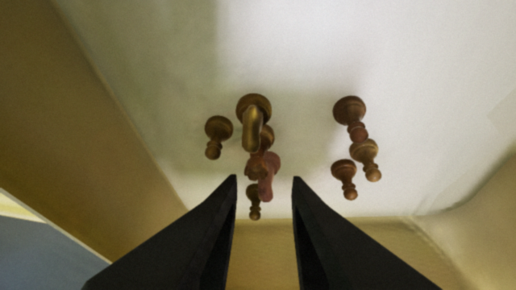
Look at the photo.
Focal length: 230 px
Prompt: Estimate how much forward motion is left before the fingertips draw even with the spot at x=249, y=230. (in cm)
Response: 1.4 cm.

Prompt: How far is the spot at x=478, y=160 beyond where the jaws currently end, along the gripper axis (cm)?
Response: 0.9 cm more.

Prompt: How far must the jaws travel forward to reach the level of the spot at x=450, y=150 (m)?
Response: Close to 0.007 m.

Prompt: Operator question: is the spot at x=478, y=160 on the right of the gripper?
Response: Yes.

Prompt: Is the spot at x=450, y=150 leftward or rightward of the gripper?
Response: From what I can see, right.

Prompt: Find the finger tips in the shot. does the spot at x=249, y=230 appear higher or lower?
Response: In the shot, the spot at x=249, y=230 appears lower than the finger tips.

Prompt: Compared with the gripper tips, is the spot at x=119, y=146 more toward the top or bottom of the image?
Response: The spot at x=119, y=146 is closer to the top edge than the gripper tips.

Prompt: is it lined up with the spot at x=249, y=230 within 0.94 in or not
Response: No.

